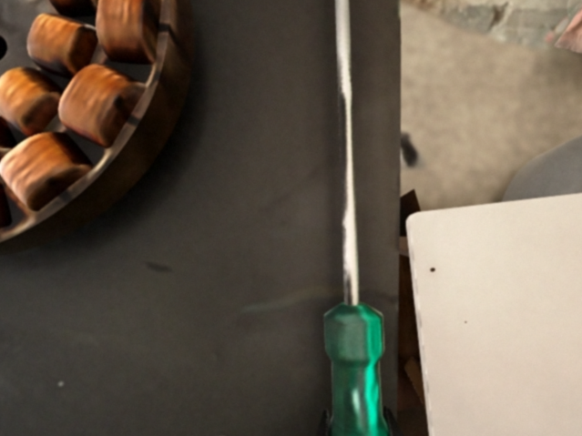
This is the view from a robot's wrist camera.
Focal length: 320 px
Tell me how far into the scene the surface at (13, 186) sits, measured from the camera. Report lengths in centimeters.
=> 9.4 cm
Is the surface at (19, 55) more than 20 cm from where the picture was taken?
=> nope
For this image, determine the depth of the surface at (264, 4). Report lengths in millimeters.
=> 138 mm
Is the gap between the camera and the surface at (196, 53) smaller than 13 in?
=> yep
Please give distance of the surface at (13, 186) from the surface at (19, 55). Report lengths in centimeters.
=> 3.9 cm
